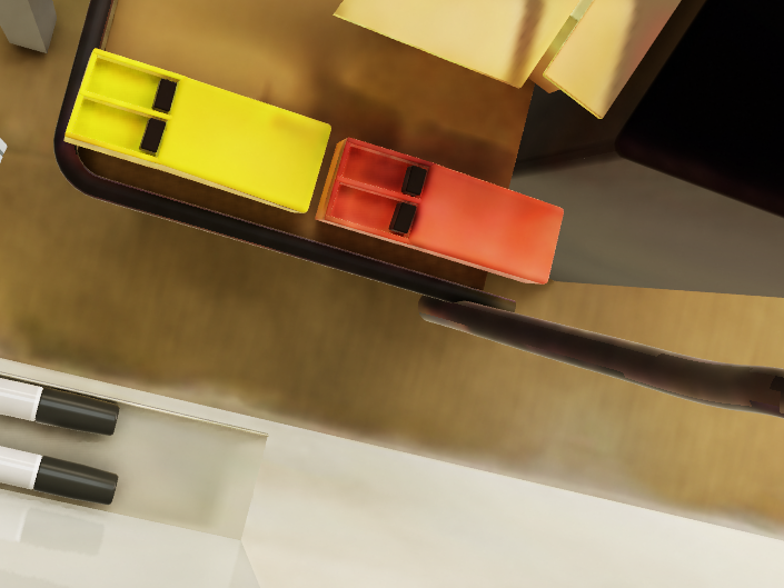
Planning a pinch grasp: is the yellow slotted block near (123, 125) narrower than the 0.089 metres finger gap? Answer yes or no.
Yes.
Looking at the red slotted block near (356, 201), how wide is it, in meters?
0.049
How big is the yellow slotted block near (123, 125) along its longest side, in meters?
0.136
what length is the red slotted block near (356, 201)
Measure in meters.
0.139
